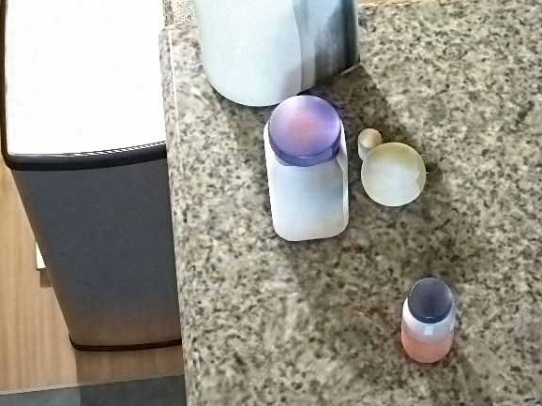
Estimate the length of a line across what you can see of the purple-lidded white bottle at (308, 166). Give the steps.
Real size ≈ 8.0 cm
Edge pixels: (267, 171), (347, 163)
Size in pixels = sqrt((347 - 267)^2 + (171 - 163)^2) = 80 px
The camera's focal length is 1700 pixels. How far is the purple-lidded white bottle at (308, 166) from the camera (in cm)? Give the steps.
Distance from the camera = focal length * real size / size in pixels = 1700 * 8.0 / 80 = 170.0 cm
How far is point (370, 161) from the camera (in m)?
1.772
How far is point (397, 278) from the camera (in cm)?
175.7
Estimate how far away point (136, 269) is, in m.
2.509
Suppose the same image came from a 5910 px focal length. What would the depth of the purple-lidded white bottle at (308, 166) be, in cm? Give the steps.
Distance from the camera = focal length * real size / size in pixels = 5910 * 8.0 / 80 = 591.0 cm
